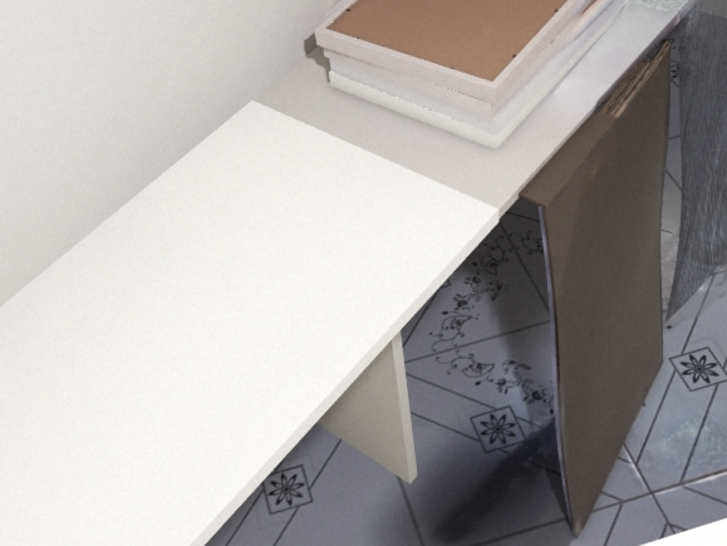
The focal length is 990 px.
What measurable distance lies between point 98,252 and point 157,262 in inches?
3.81

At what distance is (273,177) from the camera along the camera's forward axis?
1490 mm

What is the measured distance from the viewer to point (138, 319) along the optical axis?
1.329 metres

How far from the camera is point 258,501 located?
205.4 centimetres

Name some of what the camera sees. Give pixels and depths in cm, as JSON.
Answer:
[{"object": "upright brown board", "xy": [627, 141], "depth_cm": 162.7}]

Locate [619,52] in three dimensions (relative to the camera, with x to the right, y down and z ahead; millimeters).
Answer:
(409, -355, 1605)

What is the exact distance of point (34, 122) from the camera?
1276mm

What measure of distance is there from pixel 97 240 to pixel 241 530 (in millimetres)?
819

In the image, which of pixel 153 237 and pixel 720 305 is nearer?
pixel 153 237

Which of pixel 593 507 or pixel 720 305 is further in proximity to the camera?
pixel 720 305

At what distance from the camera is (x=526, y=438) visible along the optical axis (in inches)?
82.50

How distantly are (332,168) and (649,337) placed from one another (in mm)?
887

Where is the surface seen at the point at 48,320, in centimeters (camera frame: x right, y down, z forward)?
(-43.4, 6.6, 134.3)

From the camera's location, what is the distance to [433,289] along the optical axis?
133.9 centimetres

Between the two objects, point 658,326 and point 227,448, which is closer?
point 227,448

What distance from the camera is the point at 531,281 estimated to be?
2.370 m

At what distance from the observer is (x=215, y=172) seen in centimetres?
151.1

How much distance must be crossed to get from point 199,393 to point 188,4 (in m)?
0.570
